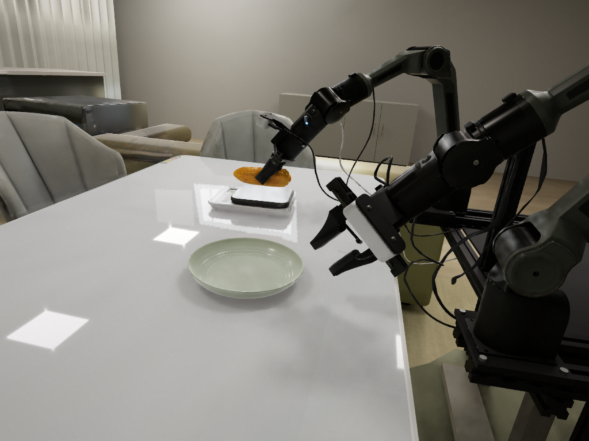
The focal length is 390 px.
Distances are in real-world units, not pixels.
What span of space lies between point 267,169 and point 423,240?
1133 mm

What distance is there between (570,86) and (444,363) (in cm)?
86.7

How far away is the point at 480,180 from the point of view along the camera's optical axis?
1.475 ft

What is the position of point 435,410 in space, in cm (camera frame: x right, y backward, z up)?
(34.1, -94.2, -46.3)

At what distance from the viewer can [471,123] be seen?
0.447 meters

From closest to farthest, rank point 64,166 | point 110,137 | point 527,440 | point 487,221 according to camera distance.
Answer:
1. point 527,440
2. point 487,221
3. point 64,166
4. point 110,137

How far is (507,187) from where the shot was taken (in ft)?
1.775

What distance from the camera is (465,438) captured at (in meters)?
0.850

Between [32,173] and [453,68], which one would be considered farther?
[32,173]

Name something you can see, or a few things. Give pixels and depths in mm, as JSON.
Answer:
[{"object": "green plate", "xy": [219, 260], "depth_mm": 680}]

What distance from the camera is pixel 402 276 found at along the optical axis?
1.865m

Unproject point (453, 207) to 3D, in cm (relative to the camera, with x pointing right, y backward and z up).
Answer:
(42.3, -103.3, 3.6)

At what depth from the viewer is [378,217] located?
452 mm

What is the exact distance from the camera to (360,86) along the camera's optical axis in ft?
2.718

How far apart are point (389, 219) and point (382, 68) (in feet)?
1.679

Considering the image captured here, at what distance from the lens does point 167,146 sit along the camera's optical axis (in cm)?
194.4

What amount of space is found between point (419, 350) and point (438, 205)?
87.5 cm

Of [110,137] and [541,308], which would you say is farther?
[110,137]
